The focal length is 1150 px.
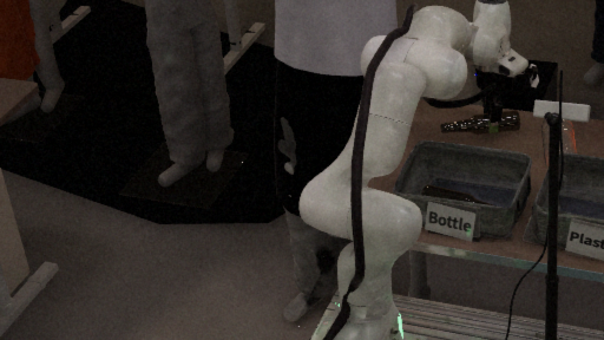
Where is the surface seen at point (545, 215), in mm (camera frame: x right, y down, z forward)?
(523, 98, 2466)

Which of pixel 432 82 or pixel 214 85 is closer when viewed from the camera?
pixel 432 82

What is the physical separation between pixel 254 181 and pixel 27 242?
0.866 meters

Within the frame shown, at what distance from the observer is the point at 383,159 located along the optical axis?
223.1cm

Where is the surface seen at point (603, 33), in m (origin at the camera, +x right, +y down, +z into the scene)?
(1.223, -0.553, 4.659)

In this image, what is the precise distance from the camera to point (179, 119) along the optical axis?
4.251 metres

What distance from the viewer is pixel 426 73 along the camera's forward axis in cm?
228.3

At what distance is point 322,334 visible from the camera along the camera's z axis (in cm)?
252.9

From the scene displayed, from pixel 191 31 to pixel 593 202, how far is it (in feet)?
6.381

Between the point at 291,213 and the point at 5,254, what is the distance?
3.480ft

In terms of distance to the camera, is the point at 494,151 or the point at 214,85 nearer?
the point at 494,151

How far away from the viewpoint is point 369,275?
2.291 metres

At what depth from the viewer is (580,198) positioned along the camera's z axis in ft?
8.631

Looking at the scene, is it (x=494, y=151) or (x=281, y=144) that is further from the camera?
(x=281, y=144)

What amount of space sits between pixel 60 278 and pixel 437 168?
5.667ft

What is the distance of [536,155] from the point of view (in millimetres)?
2806

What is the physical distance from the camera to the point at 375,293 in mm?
2328
